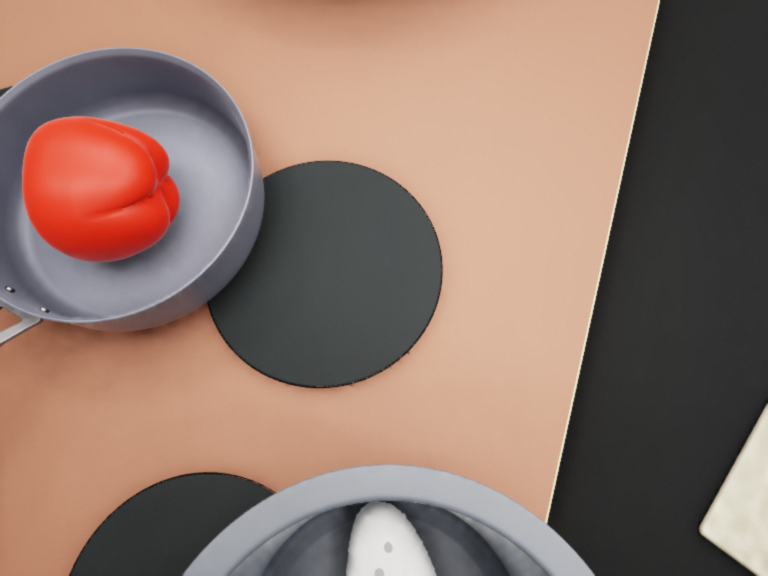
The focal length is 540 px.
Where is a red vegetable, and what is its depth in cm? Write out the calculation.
Location: (132, 192)
Edges: (101, 119), (101, 261)
Apparent size = 261 - 119 = 142 px
True size ≈ 5.4 cm
Depth = focal length * true size / apparent size = 540 * 5.4 / 142 = 20.5 cm
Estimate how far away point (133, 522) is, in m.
0.210
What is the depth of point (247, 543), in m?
0.138
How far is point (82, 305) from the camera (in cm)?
23.2
